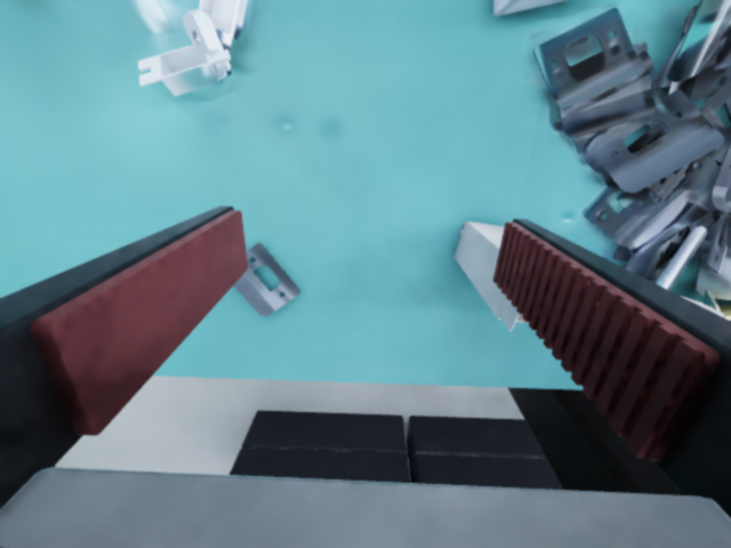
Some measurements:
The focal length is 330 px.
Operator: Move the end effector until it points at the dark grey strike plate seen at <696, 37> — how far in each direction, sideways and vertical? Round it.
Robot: 0.20 m right, then 0.09 m up
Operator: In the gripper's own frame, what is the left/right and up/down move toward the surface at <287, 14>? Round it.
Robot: 0.06 m left, then 0.11 m up
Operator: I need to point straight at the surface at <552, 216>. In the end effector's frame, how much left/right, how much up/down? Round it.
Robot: 0.15 m right, then 0.03 m down
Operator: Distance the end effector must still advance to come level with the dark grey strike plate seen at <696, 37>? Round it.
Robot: 0.13 m
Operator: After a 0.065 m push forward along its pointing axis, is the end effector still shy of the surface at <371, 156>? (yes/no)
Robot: yes
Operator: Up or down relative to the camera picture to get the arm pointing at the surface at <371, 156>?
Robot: up
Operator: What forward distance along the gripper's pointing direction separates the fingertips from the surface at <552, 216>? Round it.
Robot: 0.15 m
